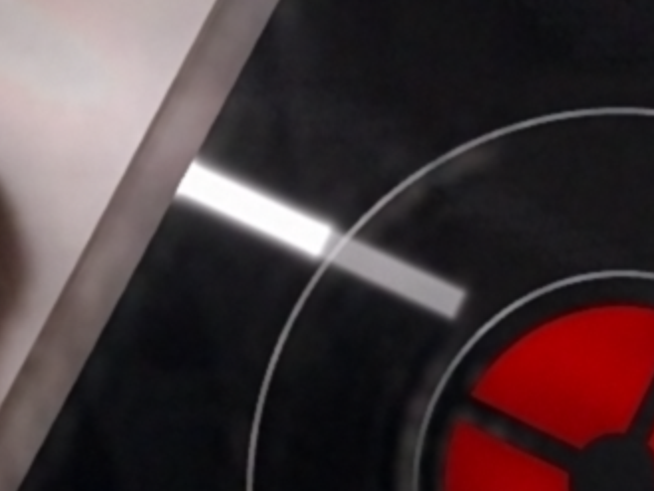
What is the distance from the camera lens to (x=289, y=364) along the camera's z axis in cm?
17.5

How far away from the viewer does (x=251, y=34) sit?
0.171 metres

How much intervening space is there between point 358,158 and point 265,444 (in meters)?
0.042

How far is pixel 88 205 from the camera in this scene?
6.83 inches

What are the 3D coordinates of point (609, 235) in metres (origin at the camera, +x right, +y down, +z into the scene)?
(0.041, -0.001, 0.181)

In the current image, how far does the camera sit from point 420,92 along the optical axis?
0.176 metres

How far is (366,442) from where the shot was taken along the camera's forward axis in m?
0.177

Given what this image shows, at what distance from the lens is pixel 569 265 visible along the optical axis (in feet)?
0.591

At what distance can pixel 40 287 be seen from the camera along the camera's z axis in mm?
173

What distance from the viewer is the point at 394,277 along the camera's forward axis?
17.6 cm

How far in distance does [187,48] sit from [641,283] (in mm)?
73

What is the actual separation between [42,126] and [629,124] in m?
0.083

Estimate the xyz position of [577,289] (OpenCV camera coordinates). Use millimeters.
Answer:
(36, 6, 180)

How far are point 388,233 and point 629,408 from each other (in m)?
0.044

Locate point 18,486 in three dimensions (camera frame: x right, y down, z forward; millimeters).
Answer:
(-42, 33, 170)

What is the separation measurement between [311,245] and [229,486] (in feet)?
0.117

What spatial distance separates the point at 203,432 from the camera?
17.3 cm

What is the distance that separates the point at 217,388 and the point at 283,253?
2.1cm
